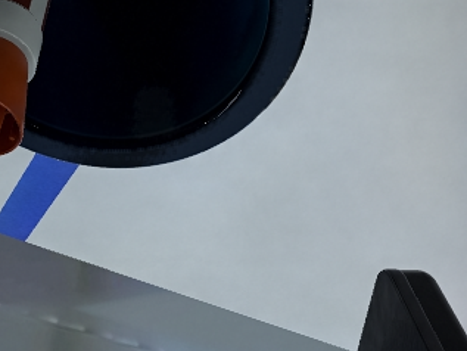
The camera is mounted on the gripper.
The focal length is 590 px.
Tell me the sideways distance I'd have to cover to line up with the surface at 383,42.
9.6 cm to the right
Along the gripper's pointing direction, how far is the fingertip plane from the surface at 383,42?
18.3 cm
